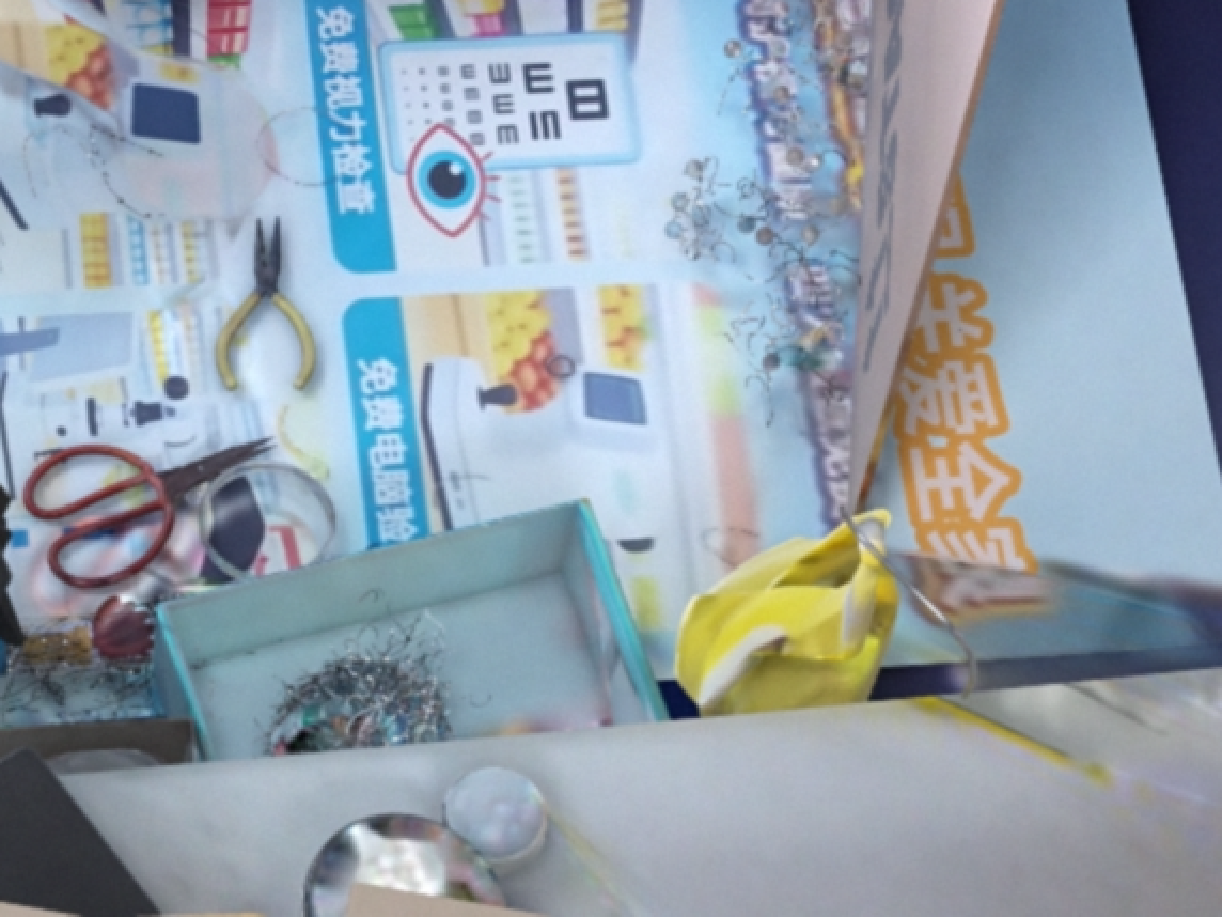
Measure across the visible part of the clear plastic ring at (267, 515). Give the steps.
Physical size ≈ 8.7 cm
Endpoints: (199, 532), (330, 500)
Size in pixels = √((330 − 199)² + (532 − 500)²) = 135 px
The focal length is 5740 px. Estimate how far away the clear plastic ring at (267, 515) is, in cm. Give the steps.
Depth = focal length × physical size / size in pixels = 5740 × 8.7 / 135 = 369.9 cm
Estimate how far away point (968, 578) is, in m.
3.670
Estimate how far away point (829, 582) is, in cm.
347.7
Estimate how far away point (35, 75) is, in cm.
379.3
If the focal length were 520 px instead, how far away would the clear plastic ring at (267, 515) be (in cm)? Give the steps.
Depth = focal length × physical size / size in pixels = 520 × 8.7 / 135 = 33.5 cm
